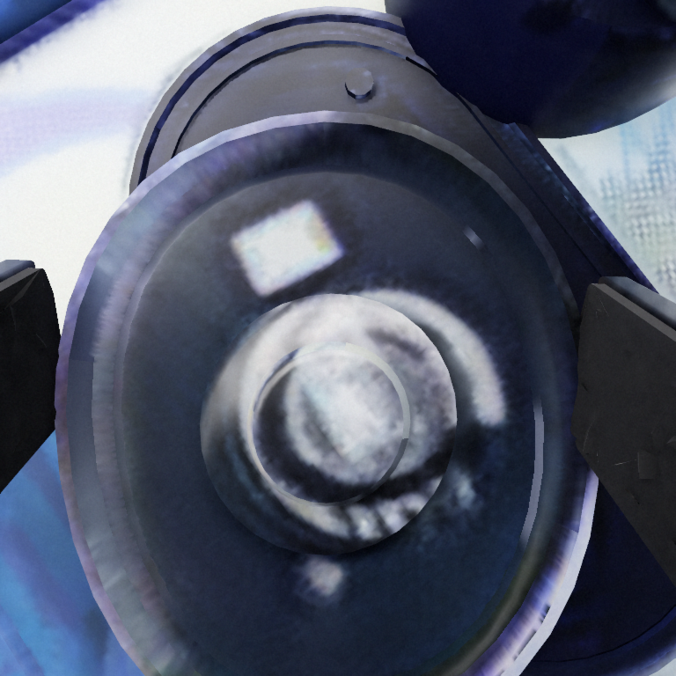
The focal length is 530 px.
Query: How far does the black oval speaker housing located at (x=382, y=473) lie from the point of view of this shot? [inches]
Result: 2.8 inches
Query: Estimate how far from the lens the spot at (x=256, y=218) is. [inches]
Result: 3.4 inches
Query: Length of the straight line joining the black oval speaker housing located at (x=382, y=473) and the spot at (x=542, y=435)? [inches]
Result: 1.1 inches
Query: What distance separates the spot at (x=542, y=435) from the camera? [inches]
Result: 3.3 inches
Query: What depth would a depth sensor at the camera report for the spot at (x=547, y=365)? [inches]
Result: 3.3 inches
